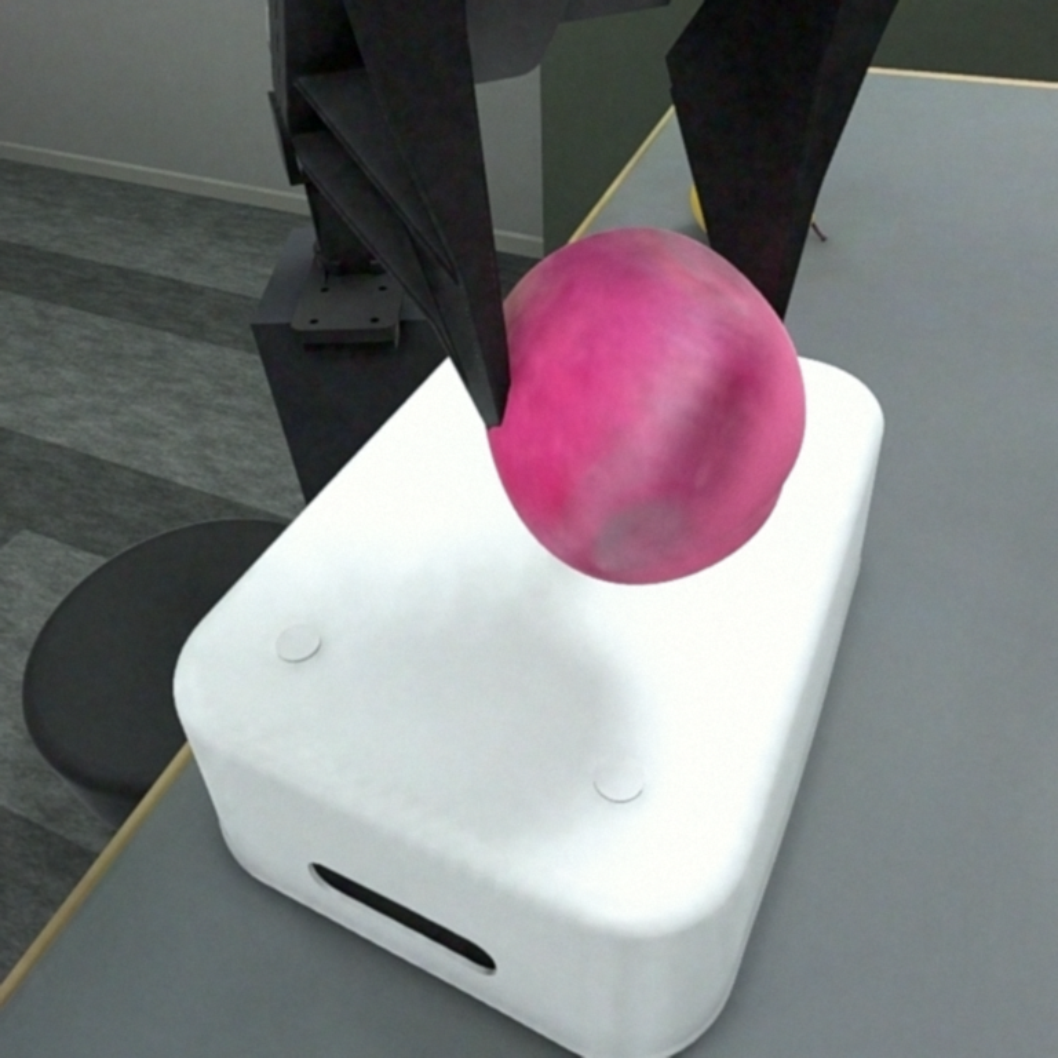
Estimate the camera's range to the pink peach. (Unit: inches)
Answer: 6.3 inches.
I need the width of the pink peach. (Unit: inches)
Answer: 2.4 inches.
